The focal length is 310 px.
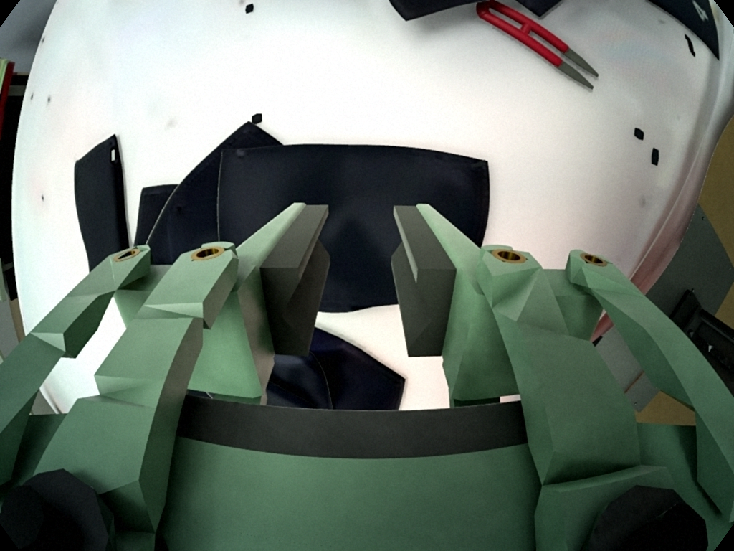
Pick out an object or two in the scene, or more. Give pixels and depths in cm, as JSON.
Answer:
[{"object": "red thread snips", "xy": [547, 35], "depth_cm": 16.6}]

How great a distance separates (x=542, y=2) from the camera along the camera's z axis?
15.3cm

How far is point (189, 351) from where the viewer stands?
0.090ft

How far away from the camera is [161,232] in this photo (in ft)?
0.912

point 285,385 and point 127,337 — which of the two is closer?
point 127,337

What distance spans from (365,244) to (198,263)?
0.687ft

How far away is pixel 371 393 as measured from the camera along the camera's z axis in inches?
11.54

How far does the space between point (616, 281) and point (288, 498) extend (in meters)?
0.054

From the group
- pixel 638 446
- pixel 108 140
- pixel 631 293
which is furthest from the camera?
pixel 108 140

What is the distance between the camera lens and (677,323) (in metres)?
0.491

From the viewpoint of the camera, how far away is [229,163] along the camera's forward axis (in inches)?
9.15

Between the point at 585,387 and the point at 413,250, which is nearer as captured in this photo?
the point at 585,387

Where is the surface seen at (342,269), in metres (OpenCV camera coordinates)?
(-0.021, -0.005, 0.258)

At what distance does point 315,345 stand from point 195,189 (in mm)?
194

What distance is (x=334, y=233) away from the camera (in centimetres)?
24.8

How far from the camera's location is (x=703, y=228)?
0.421 metres

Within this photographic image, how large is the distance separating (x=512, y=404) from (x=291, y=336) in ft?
0.155

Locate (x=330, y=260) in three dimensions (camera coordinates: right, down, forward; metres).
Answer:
(-0.030, -0.013, 0.256)
